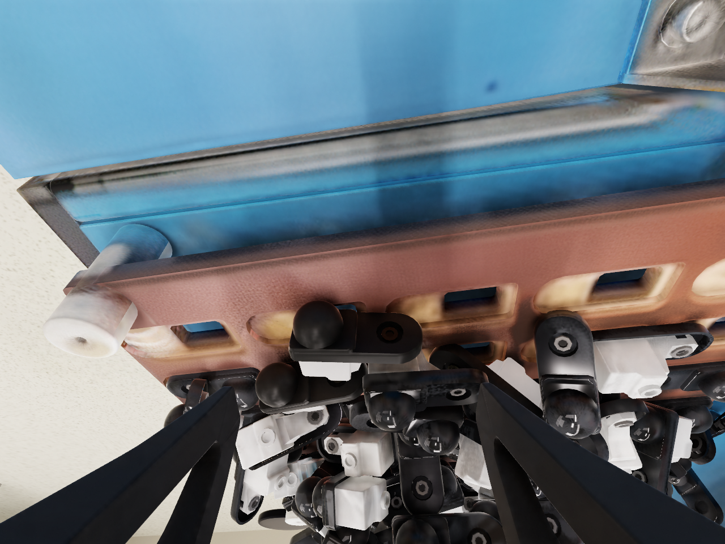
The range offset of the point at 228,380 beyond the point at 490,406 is 9 centimetres.
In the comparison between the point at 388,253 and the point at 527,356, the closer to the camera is the point at 388,253.
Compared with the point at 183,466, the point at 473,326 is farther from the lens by 8 centimetres.
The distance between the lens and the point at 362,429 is 18 centimetres.
